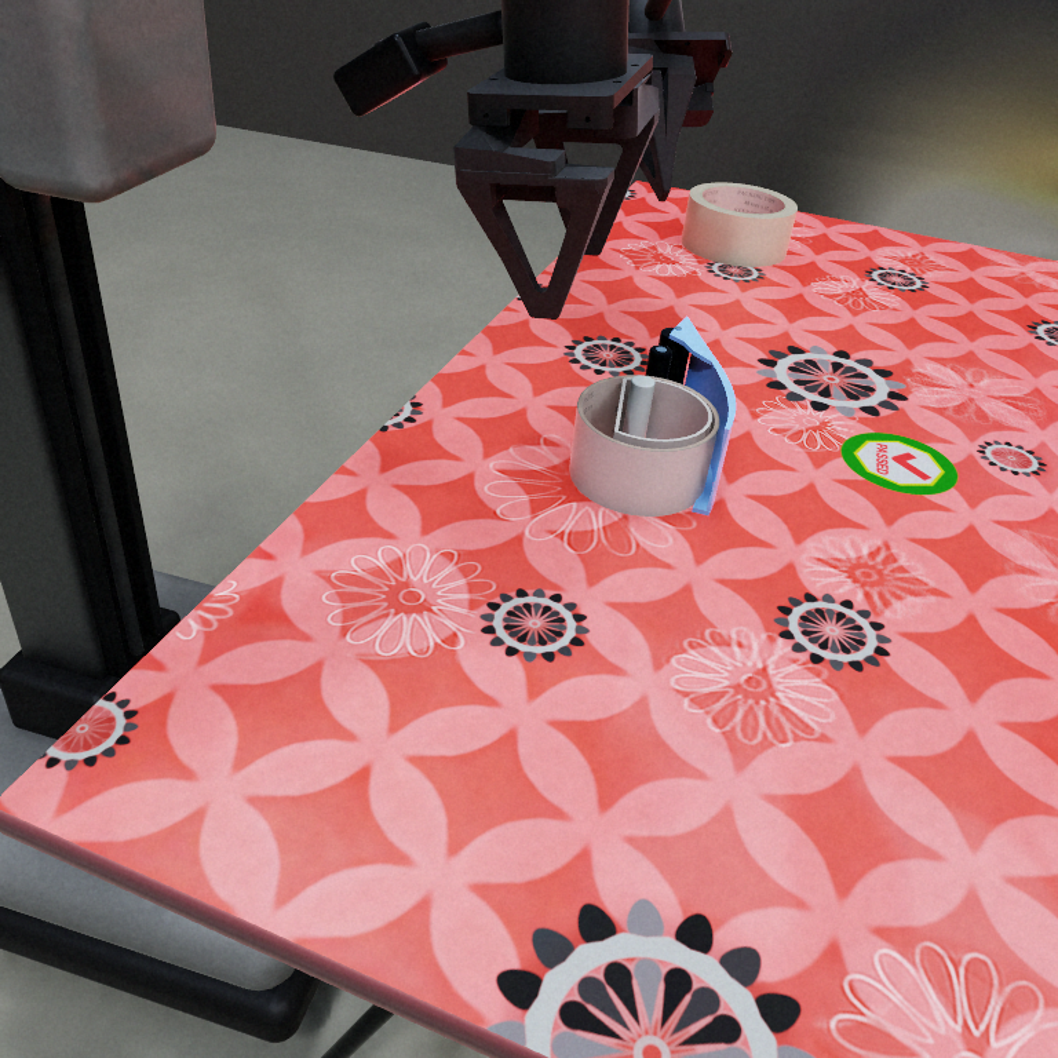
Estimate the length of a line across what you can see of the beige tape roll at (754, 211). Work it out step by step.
True size ≈ 9.7 cm
Edge pixels: (686, 215), (790, 234)
Size in pixels = √((790 - 686)² + (234 - 215)²) = 106 px
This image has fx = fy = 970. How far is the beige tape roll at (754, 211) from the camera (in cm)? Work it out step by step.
Distance = focal length × true size / size in pixels = 970 × 9.7 / 106 = 88.8 cm
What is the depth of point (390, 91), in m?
0.456
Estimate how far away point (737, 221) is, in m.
0.869
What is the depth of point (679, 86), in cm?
64.4
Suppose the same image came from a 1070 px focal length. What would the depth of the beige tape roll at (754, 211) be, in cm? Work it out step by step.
Distance = focal length × true size / size in pixels = 1070 × 9.7 / 106 = 97.9 cm
